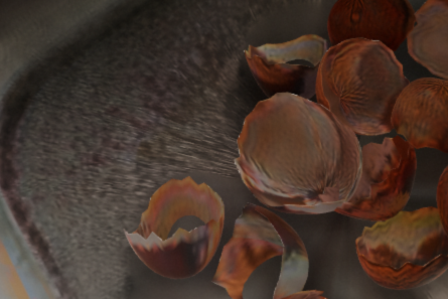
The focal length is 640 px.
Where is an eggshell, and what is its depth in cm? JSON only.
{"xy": [188, 249], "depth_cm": 25.7}
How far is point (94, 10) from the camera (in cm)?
34.9
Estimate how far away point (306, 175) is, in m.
0.285
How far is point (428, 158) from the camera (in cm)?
27.9
